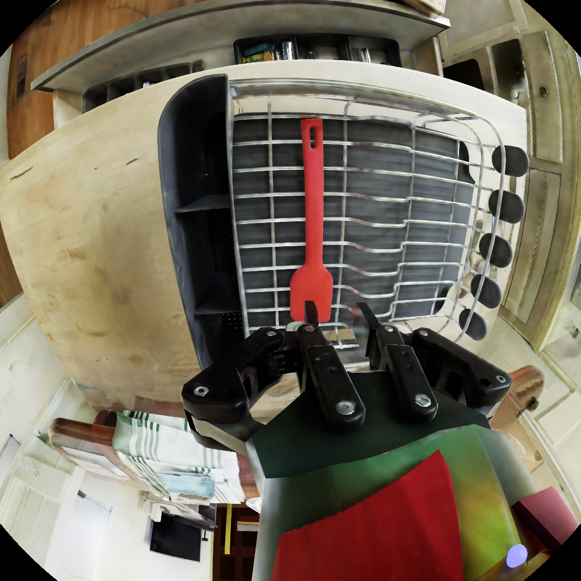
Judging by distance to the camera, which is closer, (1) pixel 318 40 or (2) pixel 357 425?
(2) pixel 357 425

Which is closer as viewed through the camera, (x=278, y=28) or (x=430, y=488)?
(x=430, y=488)

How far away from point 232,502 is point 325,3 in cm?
98.4

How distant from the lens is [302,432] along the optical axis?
0.222 feet

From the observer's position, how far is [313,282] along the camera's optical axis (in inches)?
12.68

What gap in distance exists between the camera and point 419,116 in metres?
0.23

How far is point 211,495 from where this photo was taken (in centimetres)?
33.5

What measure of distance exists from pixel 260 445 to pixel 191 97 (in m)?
0.22

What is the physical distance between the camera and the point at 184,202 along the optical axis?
0.659ft

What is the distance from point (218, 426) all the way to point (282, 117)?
0.28 metres

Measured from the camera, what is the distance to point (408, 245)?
0.35 m

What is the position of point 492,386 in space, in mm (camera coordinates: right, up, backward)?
(80, -38, -74)

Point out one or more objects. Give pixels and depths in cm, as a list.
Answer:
- black utensil holder [206, 203]: 20.4 cm
- red spatula [314, 289]: 32.6 cm
- dish drying rack [497, 251]: 25.6 cm

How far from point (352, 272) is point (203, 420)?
0.31 meters

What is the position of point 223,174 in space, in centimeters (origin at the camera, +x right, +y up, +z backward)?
(-7.4, 12.8, -25.7)

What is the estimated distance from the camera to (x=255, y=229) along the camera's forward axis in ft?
1.02

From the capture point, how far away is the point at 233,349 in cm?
10.3

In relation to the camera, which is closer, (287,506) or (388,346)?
(287,506)
